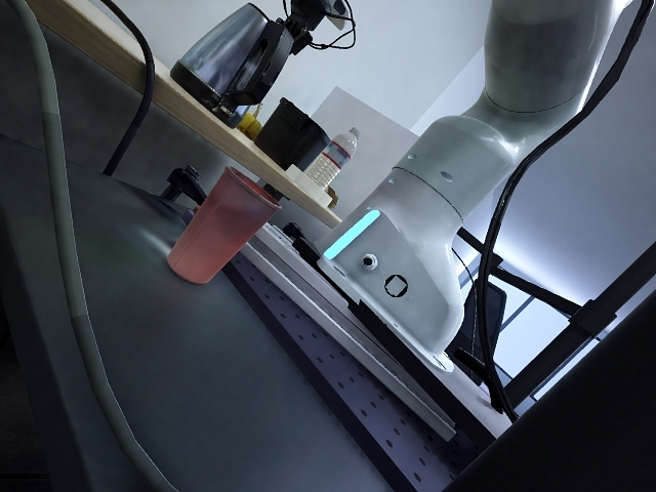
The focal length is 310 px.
Taking the red cup at (236, 213) as the closer one, how much farther is the black cord at (112, 162) (meters)? Digits only.
Answer:
0.115
Is the separation between the surface at (572, 50) and the camera under 0.57 meters?
Answer:
yep
How far apart are the surface at (85, 89) and the water bottle at (330, 164) in real space, point to point (meters)? Digits only.
Answer:
0.857
